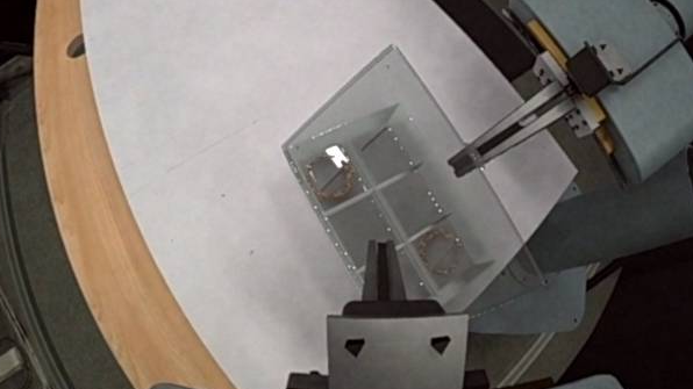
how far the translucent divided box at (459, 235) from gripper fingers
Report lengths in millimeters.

54 mm in a straight line.

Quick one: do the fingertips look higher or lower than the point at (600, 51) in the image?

The fingertips are lower in the image.

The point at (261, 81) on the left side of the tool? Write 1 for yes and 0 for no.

1

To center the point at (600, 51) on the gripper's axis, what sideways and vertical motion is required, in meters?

In the gripper's frame, pointing the fingers straight at the point at (600, 51) calls for a shift of 0.135 m to the right and 0.123 m up.

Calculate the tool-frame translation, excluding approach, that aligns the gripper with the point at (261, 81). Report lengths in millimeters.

Shift 126 mm to the left and 92 mm up.

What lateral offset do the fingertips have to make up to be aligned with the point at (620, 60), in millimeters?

It's 147 mm to the right.

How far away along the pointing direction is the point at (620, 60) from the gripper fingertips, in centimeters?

The point at (620, 60): 1.4 cm.

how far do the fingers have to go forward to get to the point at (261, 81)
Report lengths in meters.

The point at (261, 81): 0.194 m.

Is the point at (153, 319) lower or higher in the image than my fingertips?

The point at (153, 319) is lower in the image.

